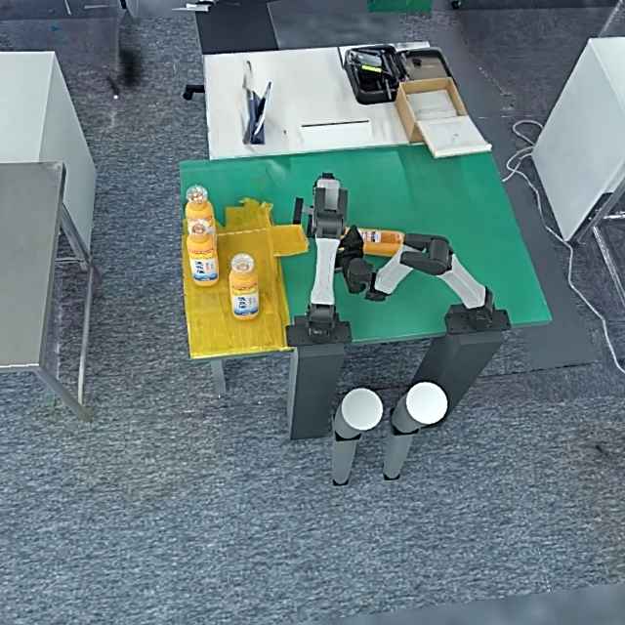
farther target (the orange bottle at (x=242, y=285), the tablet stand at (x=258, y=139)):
the tablet stand
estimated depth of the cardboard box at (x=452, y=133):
2.33 m
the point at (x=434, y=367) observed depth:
2.26 m
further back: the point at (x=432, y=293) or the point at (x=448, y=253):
the point at (x=432, y=293)
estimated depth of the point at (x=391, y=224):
2.28 m
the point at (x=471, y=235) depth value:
2.27 m
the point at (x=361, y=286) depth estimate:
1.92 m
